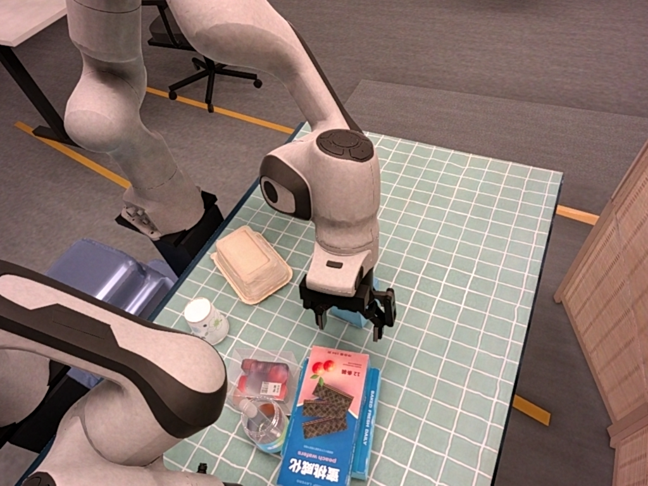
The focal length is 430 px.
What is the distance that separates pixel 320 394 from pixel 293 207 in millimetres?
304

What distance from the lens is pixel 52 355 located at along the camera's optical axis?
13.27 inches

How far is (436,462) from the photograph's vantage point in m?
0.671

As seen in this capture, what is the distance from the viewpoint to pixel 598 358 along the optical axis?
136.4cm

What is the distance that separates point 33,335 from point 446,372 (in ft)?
2.083

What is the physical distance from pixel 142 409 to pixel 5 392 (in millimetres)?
571

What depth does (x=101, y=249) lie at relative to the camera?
1.015 m

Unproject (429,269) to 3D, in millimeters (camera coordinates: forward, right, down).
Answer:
(894, 222, 56)

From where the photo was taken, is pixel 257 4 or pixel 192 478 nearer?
pixel 192 478

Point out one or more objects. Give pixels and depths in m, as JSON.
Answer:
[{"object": "blue cookie box", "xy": [369, 407], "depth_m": 0.687}, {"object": "white paper cup", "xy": [198, 314], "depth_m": 0.805}, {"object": "beige food container", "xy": [252, 274], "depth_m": 0.874}]

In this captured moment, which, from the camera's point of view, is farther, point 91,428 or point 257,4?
point 257,4

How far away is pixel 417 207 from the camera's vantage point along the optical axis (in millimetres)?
1006

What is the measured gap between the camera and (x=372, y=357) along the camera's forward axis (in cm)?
79.2

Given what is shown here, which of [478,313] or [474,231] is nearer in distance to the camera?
[478,313]

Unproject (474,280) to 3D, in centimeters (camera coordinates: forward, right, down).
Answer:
(86.4, 30.5, 7.5)

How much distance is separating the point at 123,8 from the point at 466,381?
82.8 centimetres

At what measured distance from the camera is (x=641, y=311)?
1130mm

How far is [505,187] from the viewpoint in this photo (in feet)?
3.302
